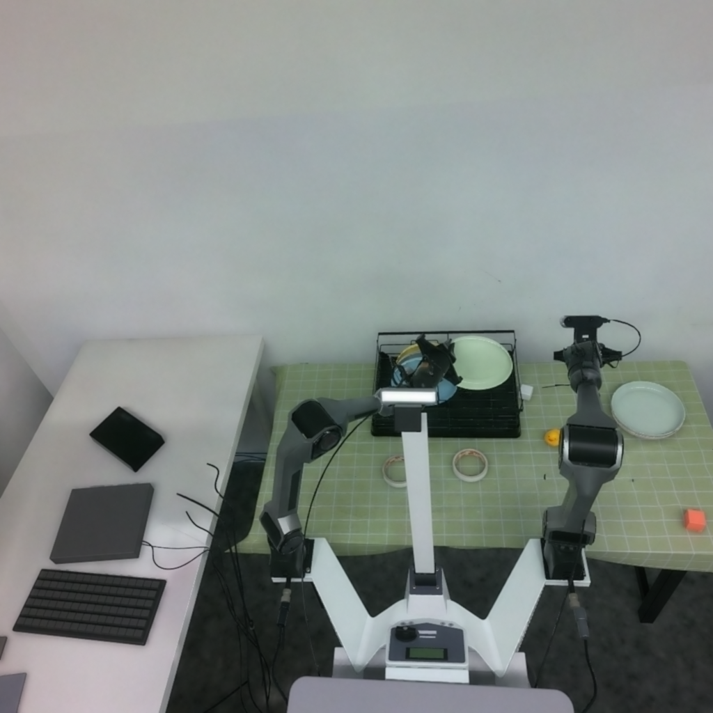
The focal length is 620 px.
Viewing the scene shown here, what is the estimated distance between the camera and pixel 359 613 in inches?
54.34

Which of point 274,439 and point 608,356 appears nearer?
point 608,356

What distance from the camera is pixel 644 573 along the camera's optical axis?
1.973 metres

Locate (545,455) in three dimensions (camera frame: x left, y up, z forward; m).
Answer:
(-0.504, -0.264, 1.650)

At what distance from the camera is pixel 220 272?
1773mm

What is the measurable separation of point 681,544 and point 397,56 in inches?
50.04

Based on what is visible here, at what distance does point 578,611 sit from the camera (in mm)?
1252

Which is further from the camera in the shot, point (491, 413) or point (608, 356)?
point (491, 413)

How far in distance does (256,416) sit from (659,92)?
160.6cm

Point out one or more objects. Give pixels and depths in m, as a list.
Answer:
- grey box (85, 518): 1.537 m
- pale green plate (649, 404): 1.704 m
- black dish rack (482, 331): 1.815 m
- keyboard (111, 615): 1.384 m
- black box (116, 439): 1.696 m

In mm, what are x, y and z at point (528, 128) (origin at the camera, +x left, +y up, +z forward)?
(-385, 510, 1384)

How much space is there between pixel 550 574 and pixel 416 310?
82.4 cm

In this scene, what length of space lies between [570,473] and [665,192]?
0.820 meters

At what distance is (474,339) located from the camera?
148.9 cm

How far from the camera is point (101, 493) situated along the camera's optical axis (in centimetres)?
158.2

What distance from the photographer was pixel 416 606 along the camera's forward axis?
1332mm

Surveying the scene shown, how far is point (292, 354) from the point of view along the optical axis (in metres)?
2.011

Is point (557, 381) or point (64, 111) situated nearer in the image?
point (64, 111)
